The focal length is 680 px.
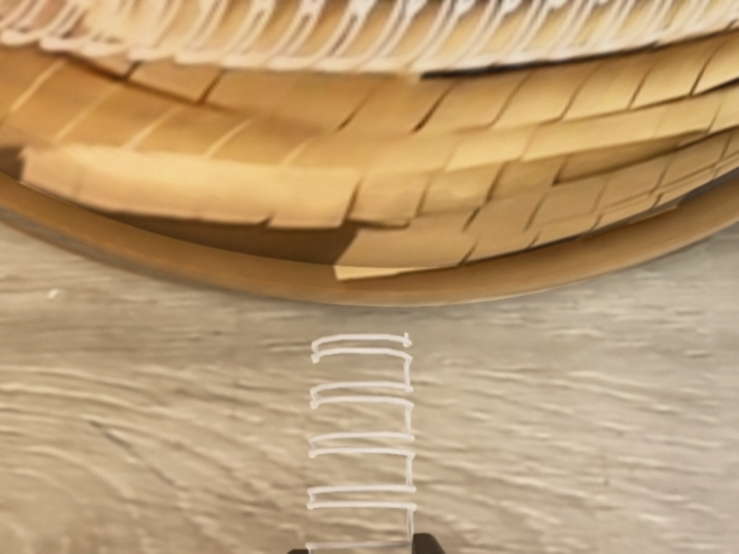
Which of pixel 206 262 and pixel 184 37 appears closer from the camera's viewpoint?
pixel 184 37

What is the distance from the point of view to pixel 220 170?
15.5 cm

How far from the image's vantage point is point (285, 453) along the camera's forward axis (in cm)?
18.0

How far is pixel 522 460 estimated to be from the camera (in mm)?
179

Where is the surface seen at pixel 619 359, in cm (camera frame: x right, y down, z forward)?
(6.9, 2.3, 18.8)

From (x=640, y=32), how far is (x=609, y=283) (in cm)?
8.3

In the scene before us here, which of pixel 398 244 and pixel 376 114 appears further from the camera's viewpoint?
pixel 398 244

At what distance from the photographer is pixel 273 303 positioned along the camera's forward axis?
7.69 inches

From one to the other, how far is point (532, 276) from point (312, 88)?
3.25 inches

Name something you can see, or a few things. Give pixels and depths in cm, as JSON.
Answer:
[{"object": "white wire segment", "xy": [366, 544], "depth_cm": 10.5}]

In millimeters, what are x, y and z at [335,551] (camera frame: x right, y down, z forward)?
(-9, 70, 171)

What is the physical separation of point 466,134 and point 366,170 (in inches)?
0.93

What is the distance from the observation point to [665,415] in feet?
0.599

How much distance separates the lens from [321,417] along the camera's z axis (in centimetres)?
18.3

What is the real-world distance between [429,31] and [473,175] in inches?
1.67

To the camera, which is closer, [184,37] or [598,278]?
[184,37]

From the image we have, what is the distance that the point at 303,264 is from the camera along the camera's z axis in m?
0.185

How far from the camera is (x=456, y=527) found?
0.173m
